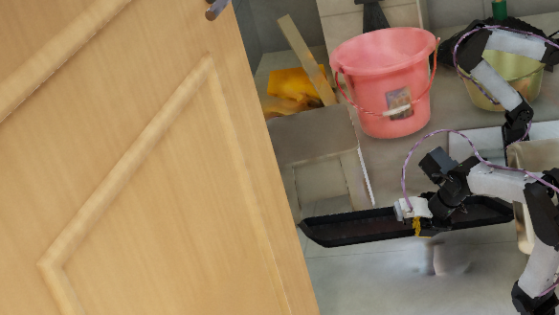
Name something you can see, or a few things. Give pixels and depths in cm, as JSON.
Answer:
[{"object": "broom", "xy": [374, 13], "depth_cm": 287.4}, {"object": "pink plastic bucket", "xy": [403, 101], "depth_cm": 262.4}, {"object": "long black tray", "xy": [387, 225], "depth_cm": 207.1}]

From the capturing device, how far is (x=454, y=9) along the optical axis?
328.7cm

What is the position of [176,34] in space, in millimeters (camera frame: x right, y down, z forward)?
(-155, -185, 1243)

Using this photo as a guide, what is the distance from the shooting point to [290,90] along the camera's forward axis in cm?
307.4

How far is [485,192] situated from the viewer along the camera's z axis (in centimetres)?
170.8

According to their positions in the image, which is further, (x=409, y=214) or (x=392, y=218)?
(x=392, y=218)

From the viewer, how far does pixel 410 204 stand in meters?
1.824

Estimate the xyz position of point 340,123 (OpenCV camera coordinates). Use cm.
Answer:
(18.2, -10.3, 245.3)

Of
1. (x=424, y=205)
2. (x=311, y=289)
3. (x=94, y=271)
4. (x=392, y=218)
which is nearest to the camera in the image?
(x=94, y=271)

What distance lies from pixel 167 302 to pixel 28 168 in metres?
0.358

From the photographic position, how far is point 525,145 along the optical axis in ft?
7.197

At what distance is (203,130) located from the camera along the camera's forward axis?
4.316 feet

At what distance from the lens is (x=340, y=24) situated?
297.7 cm

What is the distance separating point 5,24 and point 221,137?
1.733ft

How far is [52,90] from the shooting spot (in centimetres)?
96.9

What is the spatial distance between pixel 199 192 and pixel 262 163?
0.255 metres

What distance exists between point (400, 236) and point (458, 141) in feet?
2.484

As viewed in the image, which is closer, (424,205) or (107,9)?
(107,9)
